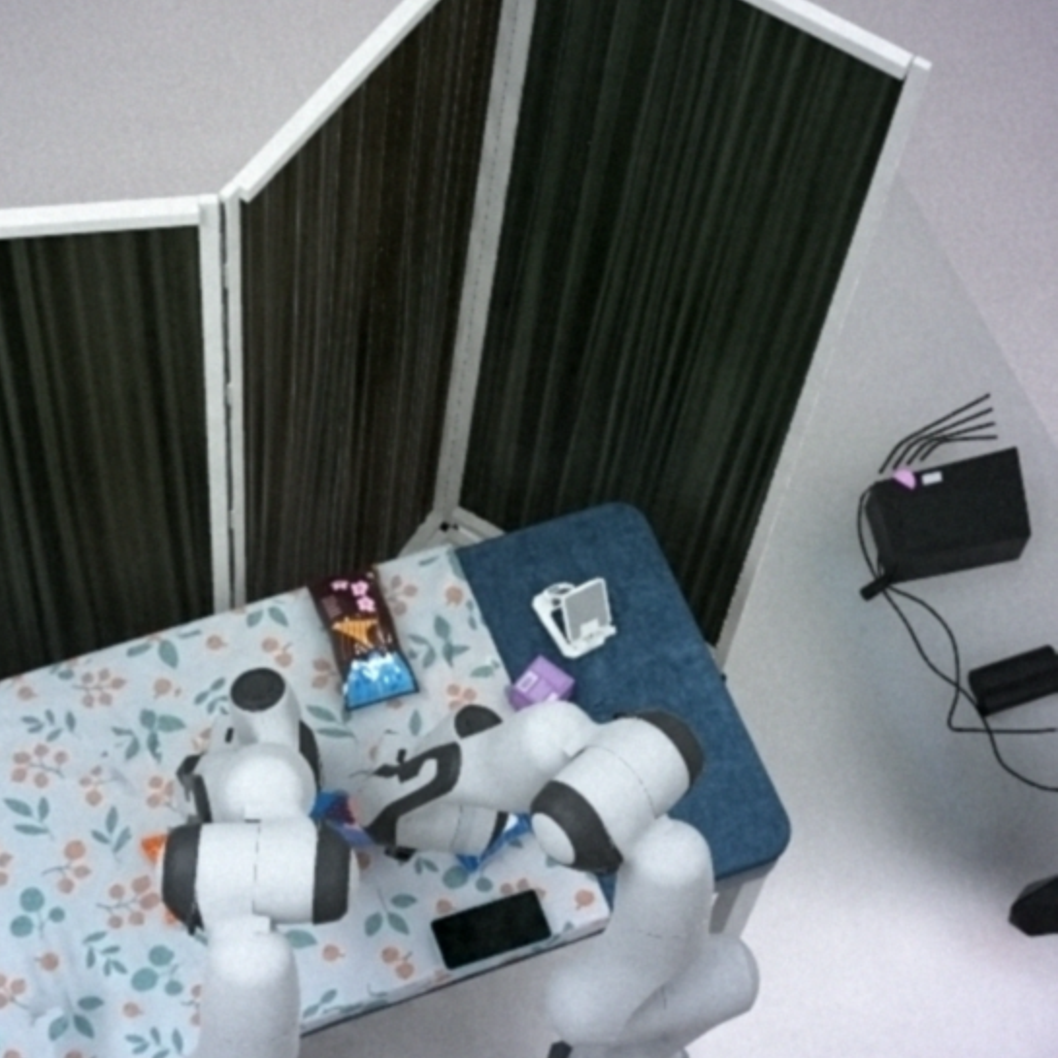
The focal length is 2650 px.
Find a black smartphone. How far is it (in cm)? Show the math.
Position in the image: (507, 932)
Opposite edges: (436, 947), (545, 912)
Size in the image = sqrt((545 - 436)**2 + (947 - 912)**2) = 114 px
True size ~ 15.2 cm
Distance from the camera = focal length * true size / size in the image = 2650 * 15.2 / 114 = 353.3 cm
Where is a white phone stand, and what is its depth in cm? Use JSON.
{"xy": [589, 620], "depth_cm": 370.2}
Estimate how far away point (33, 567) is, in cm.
367.2
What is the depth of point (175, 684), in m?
3.67
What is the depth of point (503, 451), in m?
4.35
